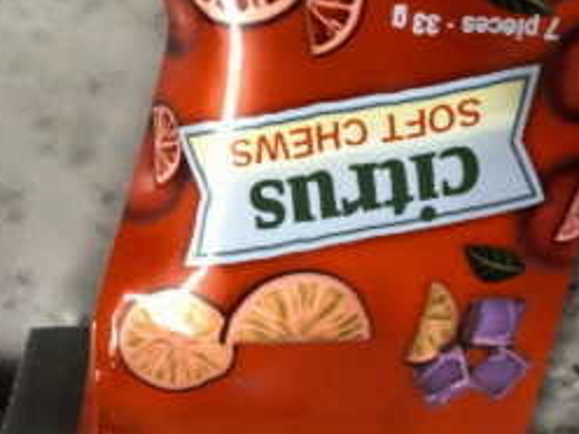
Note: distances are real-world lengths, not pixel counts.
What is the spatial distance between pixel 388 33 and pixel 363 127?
0.061 ft

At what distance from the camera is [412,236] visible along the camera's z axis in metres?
0.272

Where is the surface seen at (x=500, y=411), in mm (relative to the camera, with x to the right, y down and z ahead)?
(47, 43, 297)

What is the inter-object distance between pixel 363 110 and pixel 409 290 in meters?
0.040

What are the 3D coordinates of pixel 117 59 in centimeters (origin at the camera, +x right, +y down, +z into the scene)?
(-3.6, -3.3, 27.8)

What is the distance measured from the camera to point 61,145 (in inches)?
11.29

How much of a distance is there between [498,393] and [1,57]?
12.9 cm

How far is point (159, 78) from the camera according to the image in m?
0.276

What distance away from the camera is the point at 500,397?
295mm

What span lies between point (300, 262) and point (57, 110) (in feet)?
0.204

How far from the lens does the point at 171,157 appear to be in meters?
0.269

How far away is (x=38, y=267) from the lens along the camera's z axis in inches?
11.79

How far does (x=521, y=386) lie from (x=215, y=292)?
0.074m

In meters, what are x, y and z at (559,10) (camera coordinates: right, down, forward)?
(0.051, -0.039, 0.258)

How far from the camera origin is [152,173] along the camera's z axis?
0.890ft

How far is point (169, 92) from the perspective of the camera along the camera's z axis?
27.2 centimetres

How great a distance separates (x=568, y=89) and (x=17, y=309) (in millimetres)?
131

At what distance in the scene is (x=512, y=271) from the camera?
28.0 centimetres
